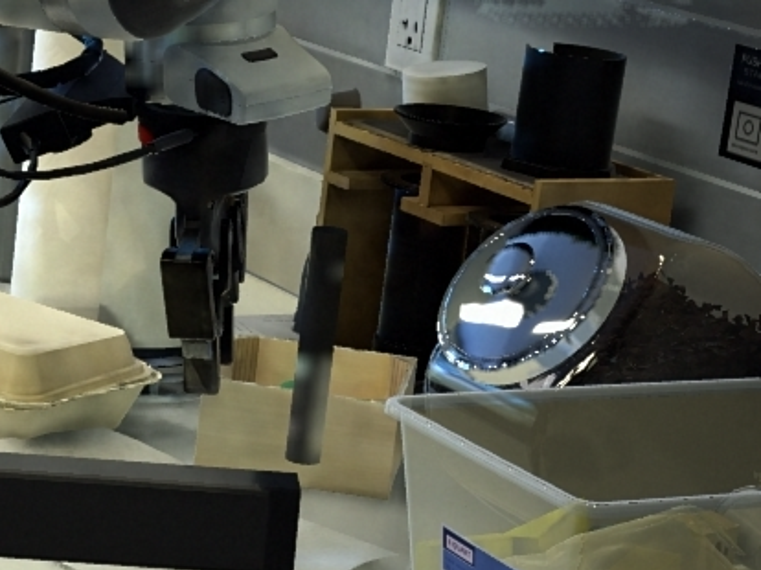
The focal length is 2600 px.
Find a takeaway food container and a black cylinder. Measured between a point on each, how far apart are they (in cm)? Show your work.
Takeaway food container: at (26, 385), depth ≈ 166.4 cm
Black cylinder: at (576, 118), depth ≈ 173.2 cm
Difference across the image ≈ 40.3 cm
Depth difference = 173.2 - 166.4 = 6.8 cm
Straight-line distance = sqrt(difference across the image^2 + depth difference^2) = sqrt(40.3^2 + 6.8^2) = 40.9 cm
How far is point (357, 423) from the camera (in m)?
1.664
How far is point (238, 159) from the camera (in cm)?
148.4
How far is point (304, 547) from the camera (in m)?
1.555
